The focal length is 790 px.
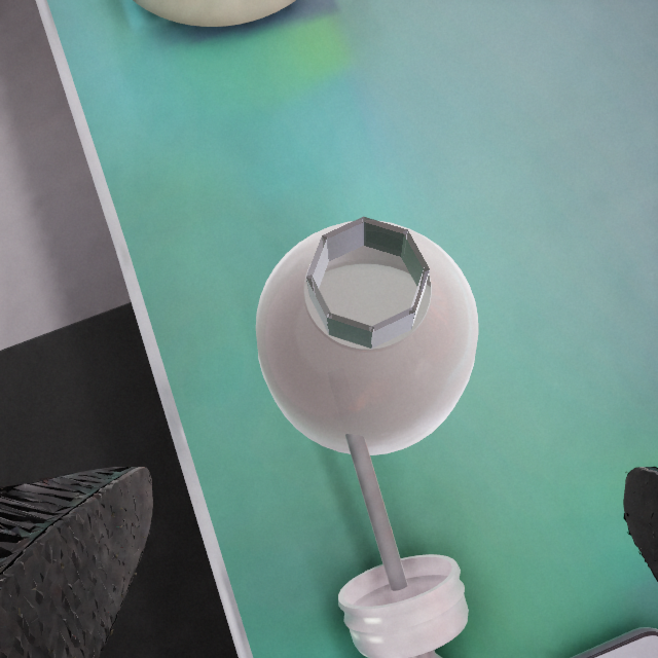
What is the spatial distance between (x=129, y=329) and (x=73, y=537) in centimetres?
66.1

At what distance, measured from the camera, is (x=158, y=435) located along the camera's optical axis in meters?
0.71

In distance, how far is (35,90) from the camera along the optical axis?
3.816ft

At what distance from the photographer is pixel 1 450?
2.341 feet

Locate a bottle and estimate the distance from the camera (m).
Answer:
[378,354], 0.197 m

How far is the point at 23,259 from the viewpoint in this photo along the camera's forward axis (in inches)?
42.78

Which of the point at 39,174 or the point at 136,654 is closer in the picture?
the point at 136,654

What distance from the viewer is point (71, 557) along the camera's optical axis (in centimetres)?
10.0

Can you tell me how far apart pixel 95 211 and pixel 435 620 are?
99.3 cm

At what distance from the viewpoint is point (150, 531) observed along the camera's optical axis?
0.69m

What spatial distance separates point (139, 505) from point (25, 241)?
1.05 m

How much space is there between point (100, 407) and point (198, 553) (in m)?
0.16

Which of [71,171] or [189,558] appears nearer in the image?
[189,558]

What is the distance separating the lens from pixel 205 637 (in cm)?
66.1

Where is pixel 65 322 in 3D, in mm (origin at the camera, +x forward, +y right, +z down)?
(1058, -353, -9)

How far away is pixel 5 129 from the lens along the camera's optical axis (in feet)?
3.76

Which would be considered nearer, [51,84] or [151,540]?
[151,540]

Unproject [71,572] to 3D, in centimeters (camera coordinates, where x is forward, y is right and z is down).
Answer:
(10.0, -3.3, 3.1)
